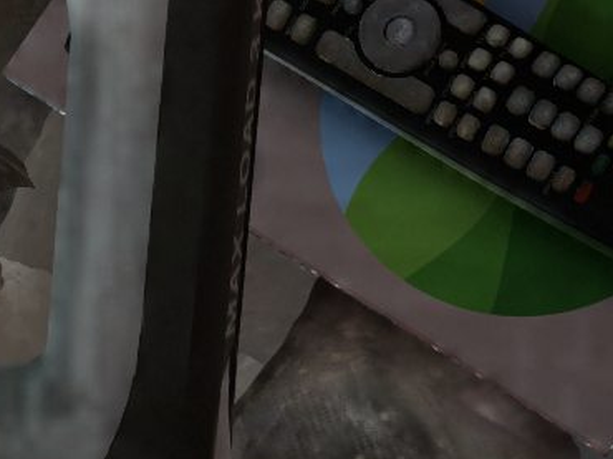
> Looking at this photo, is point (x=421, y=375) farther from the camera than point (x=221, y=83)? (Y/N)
Y
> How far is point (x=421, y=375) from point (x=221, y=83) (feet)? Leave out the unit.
1.7
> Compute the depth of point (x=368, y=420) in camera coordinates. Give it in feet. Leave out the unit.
4.7
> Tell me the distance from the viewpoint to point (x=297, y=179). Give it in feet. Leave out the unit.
4.7
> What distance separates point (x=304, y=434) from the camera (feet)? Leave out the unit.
4.7
